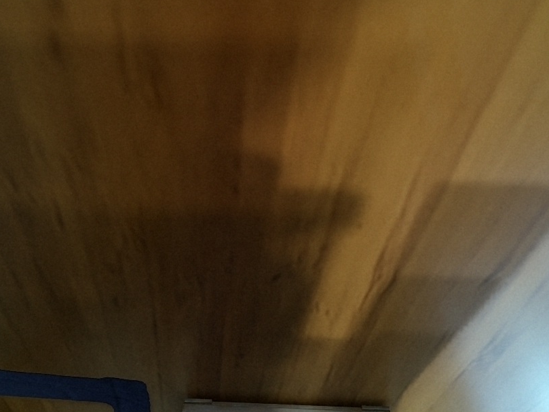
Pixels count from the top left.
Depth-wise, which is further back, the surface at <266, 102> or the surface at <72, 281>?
The surface at <72, 281>.
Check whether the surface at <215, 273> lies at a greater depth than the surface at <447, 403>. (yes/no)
No.
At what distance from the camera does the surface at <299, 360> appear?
12.2 centimeters.
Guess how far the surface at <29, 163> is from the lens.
7.7 centimeters.
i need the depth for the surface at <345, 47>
6.1 centimeters.
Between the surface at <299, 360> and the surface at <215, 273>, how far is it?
4.0 centimeters.
